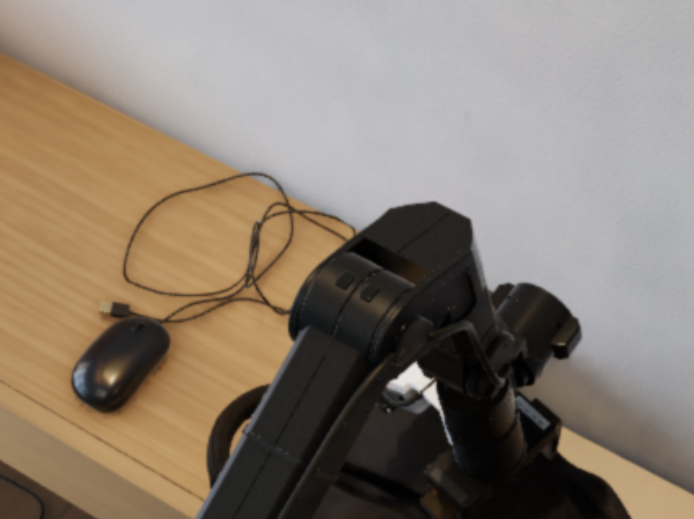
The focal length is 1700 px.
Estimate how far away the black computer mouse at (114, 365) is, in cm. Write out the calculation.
True size ≈ 10.7 cm
Edges: (83, 403), (152, 320)
Size in the image = √((152 − 83)² + (403 − 320)²) = 108 px
Distance from the camera = focal length × true size ÷ size in the image = 1700 × 10.7 ÷ 108 = 168.4 cm
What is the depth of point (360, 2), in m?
1.469
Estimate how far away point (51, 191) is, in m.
1.791
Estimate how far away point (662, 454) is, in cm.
172.3
